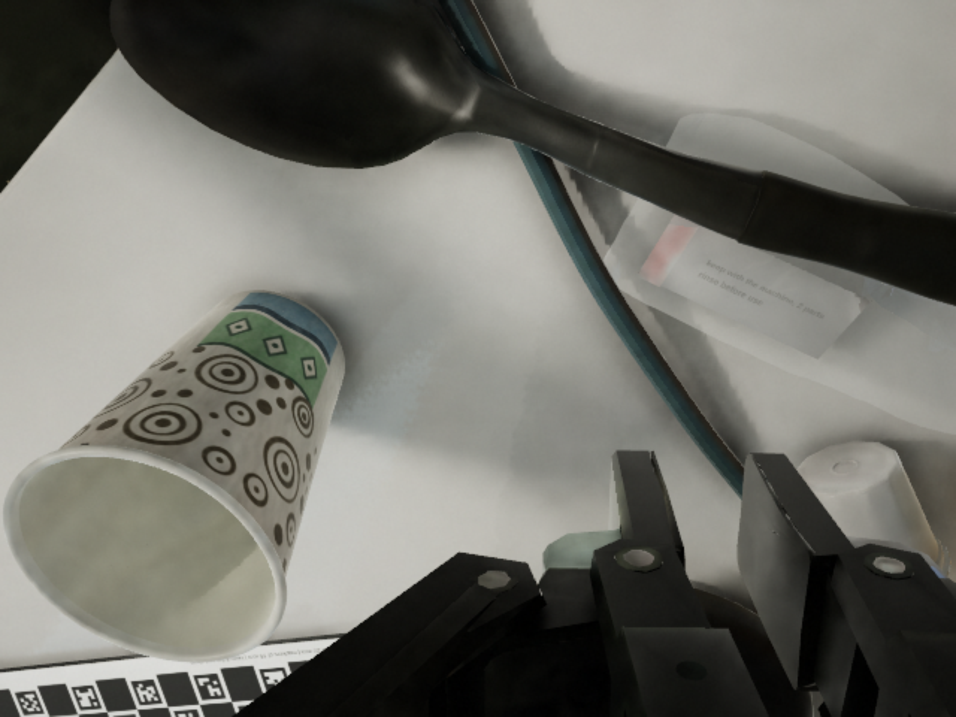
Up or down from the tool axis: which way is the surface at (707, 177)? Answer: Up
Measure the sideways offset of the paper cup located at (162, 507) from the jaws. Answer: 15.8 centimetres to the left
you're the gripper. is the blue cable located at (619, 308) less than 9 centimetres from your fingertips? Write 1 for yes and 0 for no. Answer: 0
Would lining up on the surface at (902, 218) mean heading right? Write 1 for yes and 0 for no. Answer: 1
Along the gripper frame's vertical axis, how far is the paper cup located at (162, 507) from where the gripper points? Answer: 7.7 centimetres down
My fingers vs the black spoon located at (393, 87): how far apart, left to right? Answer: 7.0 centimetres to the left
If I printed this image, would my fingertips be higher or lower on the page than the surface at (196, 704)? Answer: Higher
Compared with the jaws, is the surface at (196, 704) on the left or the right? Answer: Left
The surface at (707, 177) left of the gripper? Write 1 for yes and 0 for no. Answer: 0
